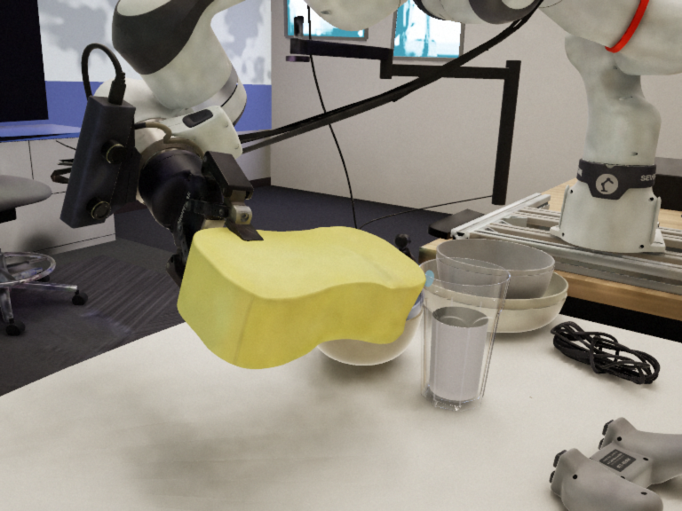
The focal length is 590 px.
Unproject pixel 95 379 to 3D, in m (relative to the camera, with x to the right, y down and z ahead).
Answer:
(-0.278, 0.140, 0.671)

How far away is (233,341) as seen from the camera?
45.8cm

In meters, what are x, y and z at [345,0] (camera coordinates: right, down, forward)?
(0.006, -0.295, 0.686)

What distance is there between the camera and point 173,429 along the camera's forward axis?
581 millimetres

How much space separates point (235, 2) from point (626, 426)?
577 millimetres

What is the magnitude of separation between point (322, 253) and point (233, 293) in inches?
4.45

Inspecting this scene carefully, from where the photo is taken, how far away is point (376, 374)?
0.703 metres

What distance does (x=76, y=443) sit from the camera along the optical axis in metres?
0.555

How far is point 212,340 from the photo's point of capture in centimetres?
46.5

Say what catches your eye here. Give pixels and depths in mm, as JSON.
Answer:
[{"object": "large beige dish", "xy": [510, 322], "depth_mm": 798}, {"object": "cup", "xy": [461, 325], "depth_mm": 595}, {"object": "yellow sponge", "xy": [296, 285], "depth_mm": 465}]

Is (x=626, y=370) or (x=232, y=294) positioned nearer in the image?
(x=232, y=294)

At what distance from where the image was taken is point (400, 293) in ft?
1.767

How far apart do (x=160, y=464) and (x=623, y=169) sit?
0.800 m

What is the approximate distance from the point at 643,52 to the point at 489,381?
1.780ft

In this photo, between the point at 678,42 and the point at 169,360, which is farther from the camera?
the point at 678,42

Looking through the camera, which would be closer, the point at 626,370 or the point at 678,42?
the point at 626,370

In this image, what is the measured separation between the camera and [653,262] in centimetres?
93.7

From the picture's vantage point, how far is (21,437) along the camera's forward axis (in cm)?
56.0
